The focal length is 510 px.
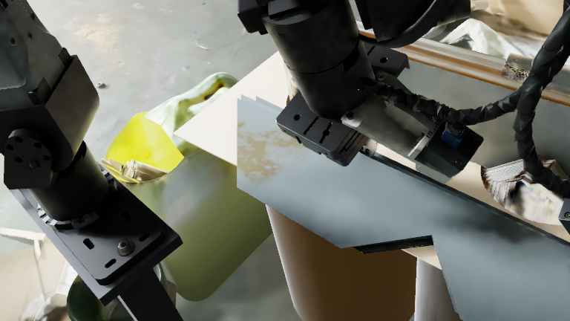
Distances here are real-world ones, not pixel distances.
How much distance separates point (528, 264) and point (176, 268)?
65.4 cm

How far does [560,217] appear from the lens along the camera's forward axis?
12.05 inches

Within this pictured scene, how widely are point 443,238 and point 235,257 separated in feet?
2.130

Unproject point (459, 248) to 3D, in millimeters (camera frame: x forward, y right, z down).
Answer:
(397, 135, 68)

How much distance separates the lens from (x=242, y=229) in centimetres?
98.2

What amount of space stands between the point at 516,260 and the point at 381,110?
5.96 inches

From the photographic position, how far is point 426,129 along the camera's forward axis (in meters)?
0.356

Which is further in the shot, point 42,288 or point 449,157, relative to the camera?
point 42,288

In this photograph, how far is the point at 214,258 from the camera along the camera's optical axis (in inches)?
37.39

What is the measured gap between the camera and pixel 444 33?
150.1 centimetres

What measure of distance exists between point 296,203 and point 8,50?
25.2 cm

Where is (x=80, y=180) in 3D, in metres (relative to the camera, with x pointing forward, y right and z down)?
(0.449, -0.180, 0.017)

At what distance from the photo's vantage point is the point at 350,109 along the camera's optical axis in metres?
0.383

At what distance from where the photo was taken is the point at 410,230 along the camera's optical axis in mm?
416

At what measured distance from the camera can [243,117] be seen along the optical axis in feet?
1.818

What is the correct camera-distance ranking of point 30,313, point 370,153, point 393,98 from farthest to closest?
point 30,313 > point 370,153 > point 393,98

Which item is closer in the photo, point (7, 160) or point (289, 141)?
point (7, 160)
